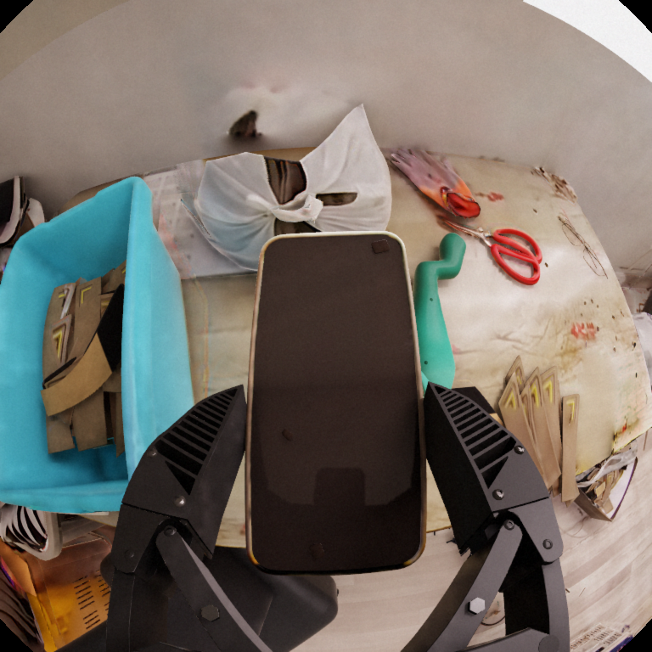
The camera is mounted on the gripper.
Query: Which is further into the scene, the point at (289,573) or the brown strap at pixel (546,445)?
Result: the brown strap at pixel (546,445)
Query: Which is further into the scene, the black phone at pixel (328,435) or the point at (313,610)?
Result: the point at (313,610)
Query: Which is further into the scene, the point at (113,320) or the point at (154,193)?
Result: the point at (154,193)
